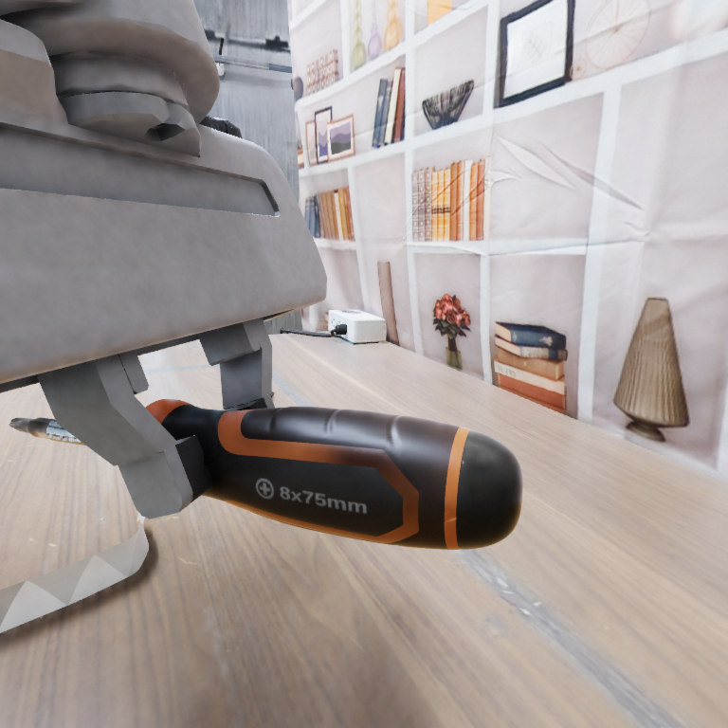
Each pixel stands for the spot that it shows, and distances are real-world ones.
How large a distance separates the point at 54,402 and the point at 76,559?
0.24 m

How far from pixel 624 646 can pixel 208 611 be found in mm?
218

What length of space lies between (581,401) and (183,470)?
518mm

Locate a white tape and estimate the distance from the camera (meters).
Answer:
(41, 599), 0.271 meters

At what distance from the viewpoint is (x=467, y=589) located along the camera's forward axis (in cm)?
29.8

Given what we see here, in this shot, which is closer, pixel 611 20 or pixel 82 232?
pixel 82 232

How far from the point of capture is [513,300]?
2.099 feet

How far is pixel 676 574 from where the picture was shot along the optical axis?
314 mm

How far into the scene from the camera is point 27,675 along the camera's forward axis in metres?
0.24

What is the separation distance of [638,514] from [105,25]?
422 mm

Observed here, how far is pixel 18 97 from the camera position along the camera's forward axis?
4.45 inches

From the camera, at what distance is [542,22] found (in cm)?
55.8

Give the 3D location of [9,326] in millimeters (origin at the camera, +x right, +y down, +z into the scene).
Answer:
(-70, -7, 100)

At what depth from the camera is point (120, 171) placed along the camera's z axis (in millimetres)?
144

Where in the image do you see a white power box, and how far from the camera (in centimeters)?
(350, 324), 95.8 centimeters

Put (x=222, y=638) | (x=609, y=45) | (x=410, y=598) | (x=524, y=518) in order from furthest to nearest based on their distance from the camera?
(x=609, y=45) > (x=524, y=518) > (x=410, y=598) > (x=222, y=638)

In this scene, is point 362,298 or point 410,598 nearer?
point 410,598

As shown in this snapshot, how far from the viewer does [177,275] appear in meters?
0.15

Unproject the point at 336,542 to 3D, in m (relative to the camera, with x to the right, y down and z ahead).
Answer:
(-0.019, 0.120, 0.341)
